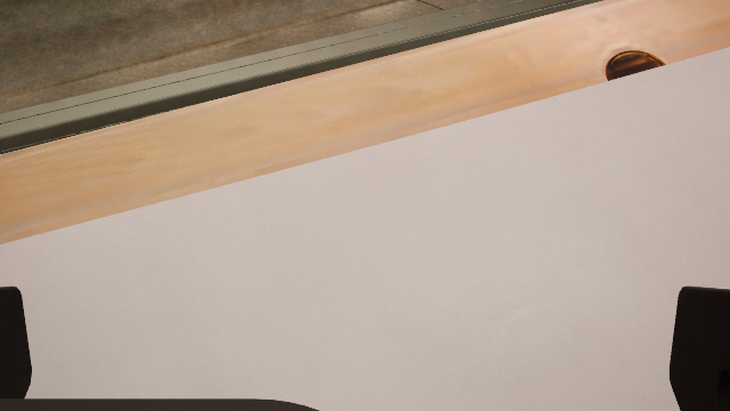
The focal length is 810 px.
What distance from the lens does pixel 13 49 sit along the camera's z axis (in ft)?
5.214

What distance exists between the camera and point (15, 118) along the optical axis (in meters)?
1.412

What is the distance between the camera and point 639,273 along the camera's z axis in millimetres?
540

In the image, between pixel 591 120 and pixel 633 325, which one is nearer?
pixel 633 325

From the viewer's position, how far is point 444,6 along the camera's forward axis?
1638 mm

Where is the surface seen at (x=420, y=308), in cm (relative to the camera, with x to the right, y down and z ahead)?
(3.6, 6.7, 52.8)

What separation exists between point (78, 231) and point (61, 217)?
0.038m

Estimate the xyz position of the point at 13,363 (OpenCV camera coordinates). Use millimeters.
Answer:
(-47, 21, 107)

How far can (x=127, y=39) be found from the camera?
5.249 ft

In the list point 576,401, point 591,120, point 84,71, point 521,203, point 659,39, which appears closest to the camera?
point 576,401

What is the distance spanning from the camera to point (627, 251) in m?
0.550

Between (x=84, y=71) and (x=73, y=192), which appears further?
(x=84, y=71)

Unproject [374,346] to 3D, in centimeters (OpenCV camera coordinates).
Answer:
(0.6, 8.9, 51.4)

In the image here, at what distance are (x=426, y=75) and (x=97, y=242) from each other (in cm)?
29.0

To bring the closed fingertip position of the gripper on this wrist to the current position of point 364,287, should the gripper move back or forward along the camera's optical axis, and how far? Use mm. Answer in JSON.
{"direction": "forward", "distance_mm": 426}

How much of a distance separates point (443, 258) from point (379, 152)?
10.0 centimetres

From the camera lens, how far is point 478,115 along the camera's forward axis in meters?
0.643

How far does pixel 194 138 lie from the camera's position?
0.635 metres

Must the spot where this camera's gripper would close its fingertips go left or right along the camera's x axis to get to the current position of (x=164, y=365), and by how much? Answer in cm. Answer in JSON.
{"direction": "left", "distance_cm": 12.3}

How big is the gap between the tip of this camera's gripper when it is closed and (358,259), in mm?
438

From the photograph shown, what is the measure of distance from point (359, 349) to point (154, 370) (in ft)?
0.423

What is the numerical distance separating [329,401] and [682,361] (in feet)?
1.323

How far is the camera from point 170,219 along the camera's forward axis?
57.0 centimetres

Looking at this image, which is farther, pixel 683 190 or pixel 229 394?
pixel 683 190

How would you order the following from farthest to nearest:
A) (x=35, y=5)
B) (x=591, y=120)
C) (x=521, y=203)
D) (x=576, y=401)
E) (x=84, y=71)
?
1. (x=35, y=5)
2. (x=84, y=71)
3. (x=591, y=120)
4. (x=521, y=203)
5. (x=576, y=401)

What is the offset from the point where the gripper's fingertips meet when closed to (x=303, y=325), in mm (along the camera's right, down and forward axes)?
(-37, 60, 411)

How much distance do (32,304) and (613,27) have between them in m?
0.509
